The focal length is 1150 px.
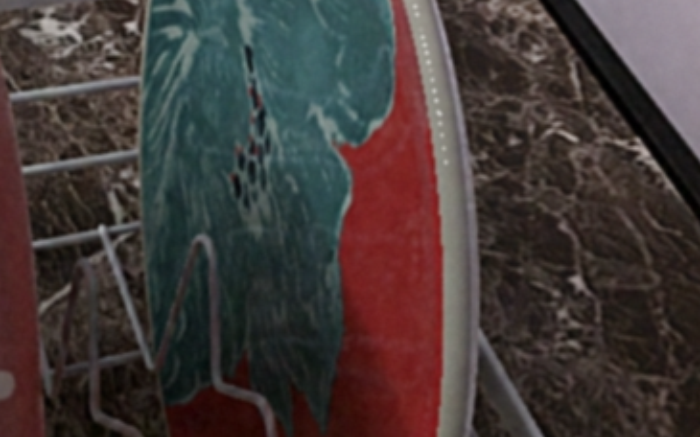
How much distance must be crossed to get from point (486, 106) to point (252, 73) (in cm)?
22.5

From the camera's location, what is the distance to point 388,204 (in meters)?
0.248

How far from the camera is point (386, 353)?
253 mm

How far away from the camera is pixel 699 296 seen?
0.446 meters

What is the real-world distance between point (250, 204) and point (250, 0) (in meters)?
0.057

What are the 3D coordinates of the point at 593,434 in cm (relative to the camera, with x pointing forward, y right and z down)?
(39.3, 8.5, 7.5)

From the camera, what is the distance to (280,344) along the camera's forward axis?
1.038 ft

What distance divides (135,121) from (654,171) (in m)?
0.228

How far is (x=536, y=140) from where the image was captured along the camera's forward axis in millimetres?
513

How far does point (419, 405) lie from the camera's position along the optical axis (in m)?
0.235

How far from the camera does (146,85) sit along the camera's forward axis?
0.368 m

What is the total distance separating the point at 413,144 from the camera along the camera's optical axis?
0.232 meters

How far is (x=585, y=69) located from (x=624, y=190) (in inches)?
3.49

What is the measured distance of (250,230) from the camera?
0.335 metres

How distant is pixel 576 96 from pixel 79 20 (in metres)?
0.238

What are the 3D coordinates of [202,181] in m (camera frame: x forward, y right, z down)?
(0.361, -0.045, -0.011)

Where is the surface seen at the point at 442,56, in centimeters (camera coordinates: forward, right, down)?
(19.1, 1.5, -2.7)
